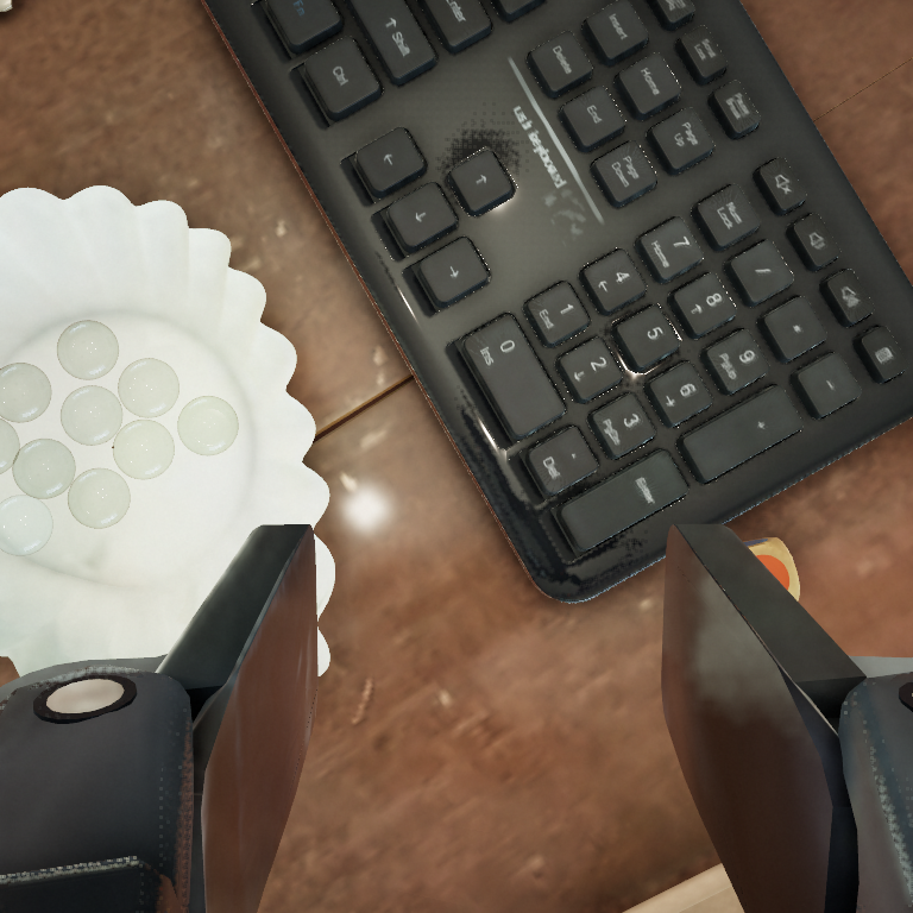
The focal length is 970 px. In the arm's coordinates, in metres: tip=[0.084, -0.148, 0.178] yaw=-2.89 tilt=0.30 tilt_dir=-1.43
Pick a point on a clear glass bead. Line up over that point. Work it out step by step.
Clear glass bead: pixel (18, 381)
Going straight down, the gripper lands at: (447, 560)
Error right in the image ≈ -0.127 m
Error up in the image ≈ 0.052 m
Image right, in the arm's axes = (cos(yaw), sin(yaw)) = (cos(-2.89), sin(-2.89)) = (-0.969, -0.249)
Image up, in the arm's axes = (-sin(yaw), cos(yaw)) = (0.249, -0.969)
Move = error right * image right + error up * image up = -0.127 * (-0.969, -0.249) + 0.052 * (0.249, -0.969) = (0.136, -0.019) m
Target = tip + move = (0.084, -0.148) + (0.136, -0.019) = (0.220, -0.167) m
Distance to move = sqrt(0.136^2 + (-0.019)^2) = 0.137 m
Lined up already (within 0.02 m)? 0.137 >= 0.02, so no
